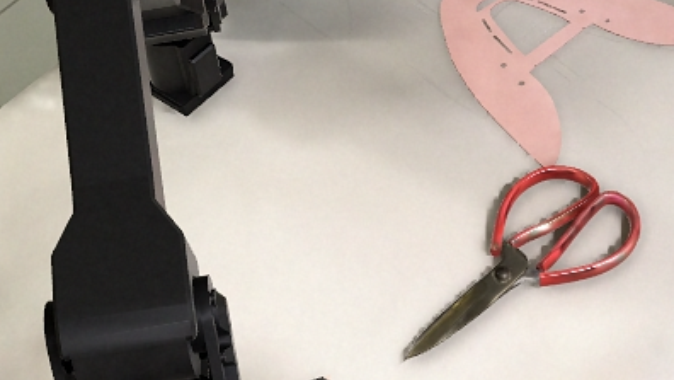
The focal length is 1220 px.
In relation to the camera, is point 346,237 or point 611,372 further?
point 346,237

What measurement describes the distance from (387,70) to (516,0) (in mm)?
136

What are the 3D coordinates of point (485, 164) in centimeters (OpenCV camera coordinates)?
(11.6, -2.0, 96.3)

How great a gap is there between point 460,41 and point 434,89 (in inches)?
2.27

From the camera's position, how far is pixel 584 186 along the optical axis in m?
0.935

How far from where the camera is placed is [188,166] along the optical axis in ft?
3.248

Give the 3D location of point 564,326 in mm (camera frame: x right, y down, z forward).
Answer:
(158, 95, 861)

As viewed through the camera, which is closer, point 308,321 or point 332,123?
point 308,321

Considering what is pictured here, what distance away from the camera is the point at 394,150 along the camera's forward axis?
0.980 metres

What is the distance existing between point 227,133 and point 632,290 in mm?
348

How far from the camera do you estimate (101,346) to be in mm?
526

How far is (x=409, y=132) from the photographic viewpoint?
992 millimetres

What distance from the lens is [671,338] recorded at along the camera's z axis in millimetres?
848

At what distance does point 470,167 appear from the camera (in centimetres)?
96.2

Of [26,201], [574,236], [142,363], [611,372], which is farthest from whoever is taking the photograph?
[26,201]

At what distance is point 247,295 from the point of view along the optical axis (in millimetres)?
902

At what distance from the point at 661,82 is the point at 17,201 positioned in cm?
53.0
